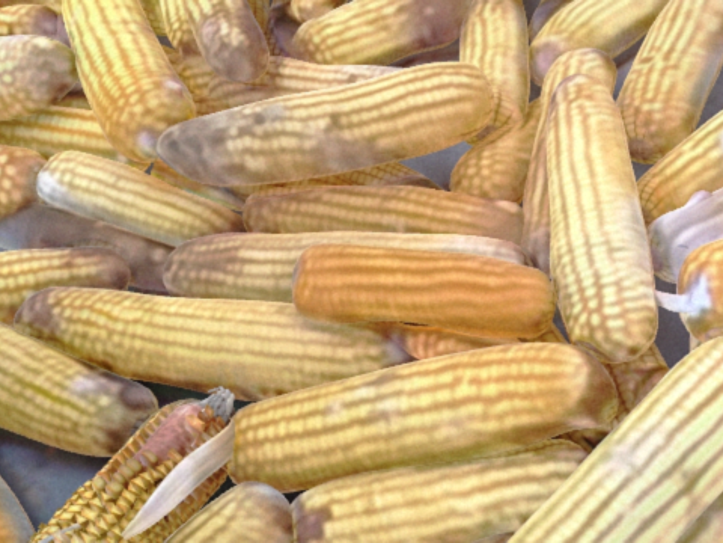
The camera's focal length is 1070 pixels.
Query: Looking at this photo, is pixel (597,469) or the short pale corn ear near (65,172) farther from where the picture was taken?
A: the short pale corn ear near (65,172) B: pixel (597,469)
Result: A
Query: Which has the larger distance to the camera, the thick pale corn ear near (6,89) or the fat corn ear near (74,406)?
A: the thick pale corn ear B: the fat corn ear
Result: A
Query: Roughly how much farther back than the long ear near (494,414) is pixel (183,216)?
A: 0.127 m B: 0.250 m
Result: A
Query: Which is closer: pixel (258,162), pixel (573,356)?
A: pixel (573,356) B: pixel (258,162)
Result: A
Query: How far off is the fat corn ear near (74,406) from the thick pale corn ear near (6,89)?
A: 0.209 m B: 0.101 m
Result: A
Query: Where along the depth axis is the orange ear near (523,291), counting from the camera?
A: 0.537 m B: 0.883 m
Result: A
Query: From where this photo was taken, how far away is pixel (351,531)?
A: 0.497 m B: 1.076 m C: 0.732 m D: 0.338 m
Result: A
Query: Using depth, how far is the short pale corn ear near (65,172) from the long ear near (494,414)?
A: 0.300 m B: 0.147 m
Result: A
